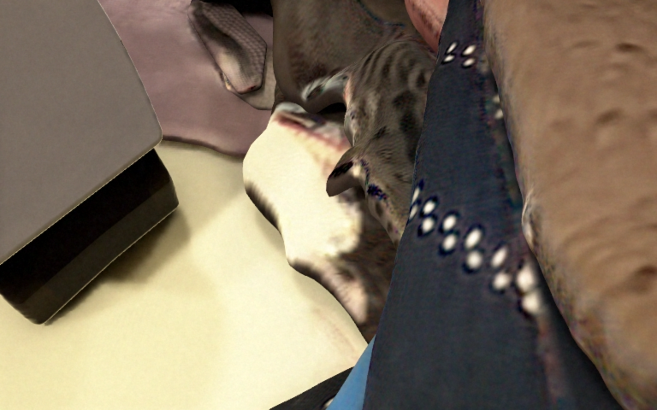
Q1. distance from camera to the surface at [221, 114], in inches? A rough figure will do. Leave out the unit.
A1. 13

Q2. At what distance from the camera does the surface at [68, 229] appear, in inches? A rough figure will do. Leave out the unit.
A2. 9

Q3. What's the spatial distance between the surface at [559, 254] and the surface at [245, 361], in inches? A rough figure will do. Leave out the unit.
A3. 7

Q4. the depth at the surface at [245, 361], in inches? A rough figure will do. Leave out the unit.
A4. 9

Q5. What's the 3D distance the surface at [64, 270] to the surface at [68, 229], in inches? A rough figure will do. Leave out the unit.
A5. 1

Q6. Less than 6.6 inches between the lens and the surface at [559, 254]? (yes/no)
A6. yes

Q7. Work out how far the surface at [64, 270] is from the camera's viewpoint. (in inches) A rough figure will do. Leave out the unit.
A7. 9

